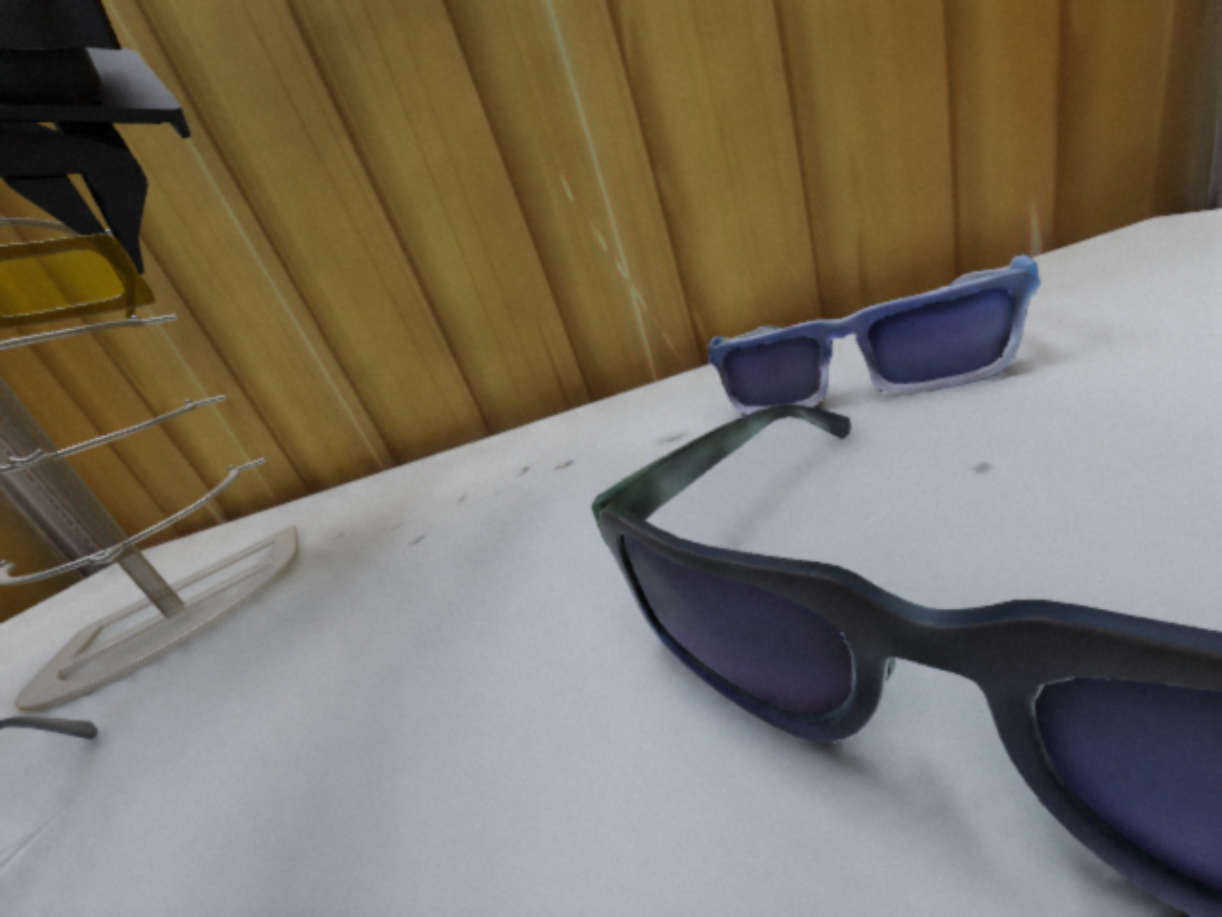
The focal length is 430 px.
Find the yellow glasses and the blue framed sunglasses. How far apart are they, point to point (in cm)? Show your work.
Yellow glasses: pixel (96, 262), depth ≈ 23.4 cm
Blue framed sunglasses: pixel (753, 367), depth ≈ 24.5 cm
Gap in the image plane ≈ 36.1 cm
Depth gap = 24.5 − 23.4 = 1.1 cm
Total distance = √(gap in the image plane² + depth gap²) = √(36.1² + 1.1²) = 36.1 cm
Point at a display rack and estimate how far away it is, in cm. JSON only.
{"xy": [79, 495], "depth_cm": 24.4}
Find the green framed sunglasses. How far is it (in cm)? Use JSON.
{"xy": [1156, 696], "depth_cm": 4.4}
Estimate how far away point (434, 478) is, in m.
0.37
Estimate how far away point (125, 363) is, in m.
0.46
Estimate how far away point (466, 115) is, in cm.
36.0
